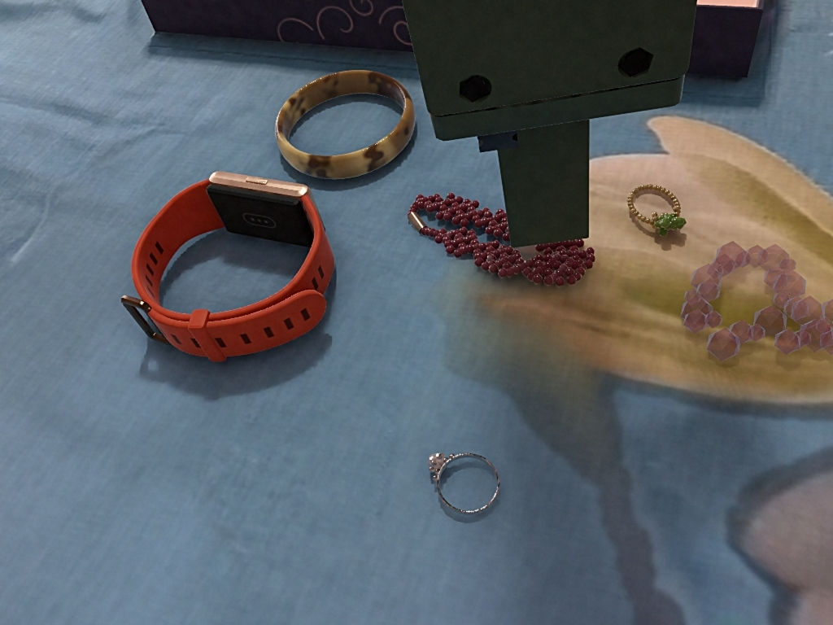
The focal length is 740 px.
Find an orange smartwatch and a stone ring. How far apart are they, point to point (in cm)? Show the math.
Orange smartwatch: pixel (219, 203), depth ~ 28.7 cm
Stone ring: pixel (439, 460), depth ~ 22.5 cm
Gap across the image ~ 12.1 cm
Depth gap = 28.7 - 22.5 = 6.2 cm
Total distance = sqrt(gap across the image**2 + depth gap**2) = sqrt(12.1**2 + 6.2**2) = 13.6 cm
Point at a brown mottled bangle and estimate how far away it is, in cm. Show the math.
Location: (346, 82)
Edges: (278, 147), (412, 102)
Apparent size = sqrt((412 - 278)**2 + (147 - 102)**2) = 141 px
Real size ~ 6.1 cm
Distance from the camera = focal length * real size / apparent size = 740 * 6.1 / 141 = 32.0 cm
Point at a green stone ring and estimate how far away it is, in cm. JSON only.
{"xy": [673, 221], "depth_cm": 26.3}
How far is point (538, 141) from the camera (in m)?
0.194
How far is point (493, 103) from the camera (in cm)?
12.4
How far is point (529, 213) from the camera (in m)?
0.219
